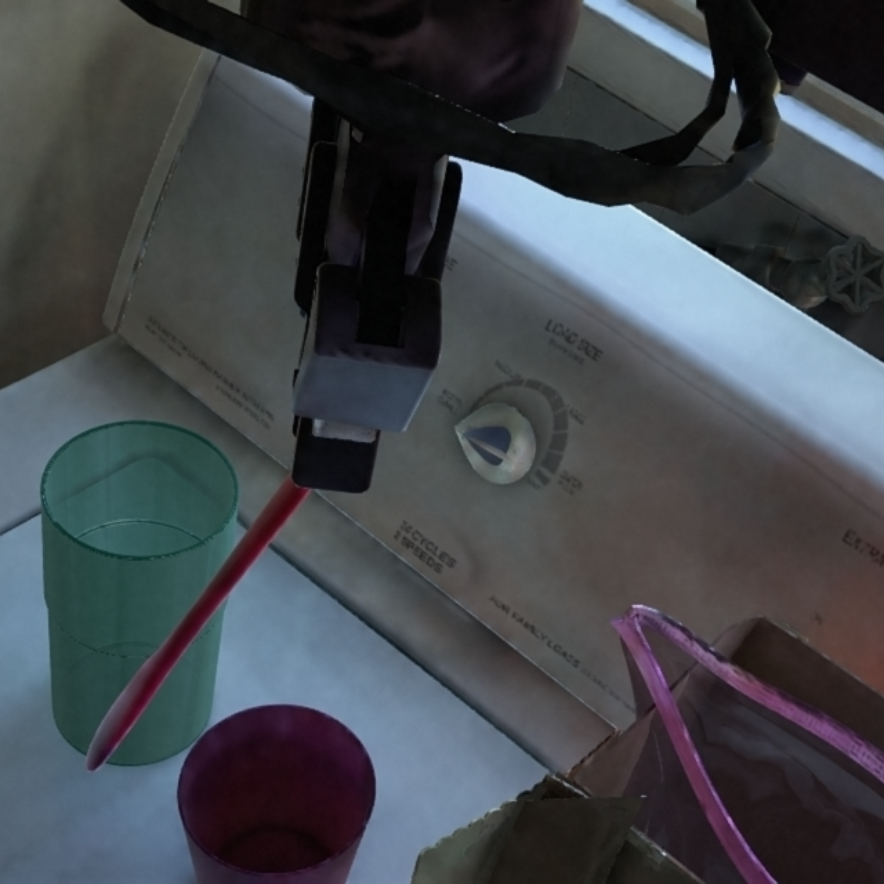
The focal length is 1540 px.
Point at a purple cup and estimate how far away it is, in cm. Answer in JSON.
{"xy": [297, 823], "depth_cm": 66.8}
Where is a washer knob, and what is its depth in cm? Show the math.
Pixel: (503, 456)
Opposite edges: (477, 409), (522, 476)
Span in pixels = sqrt((522 - 477)^2 + (476 - 409)^2) = 81 px
Real span: about 3.8 cm
Distance = focal length * real span / span in pixels = 1540 * 3.8 / 81 = 72.2 cm
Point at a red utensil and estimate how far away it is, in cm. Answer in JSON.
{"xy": [140, 695], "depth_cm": 48.0}
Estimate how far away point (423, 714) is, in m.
0.74
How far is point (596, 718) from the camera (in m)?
0.75
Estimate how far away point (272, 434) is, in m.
0.82
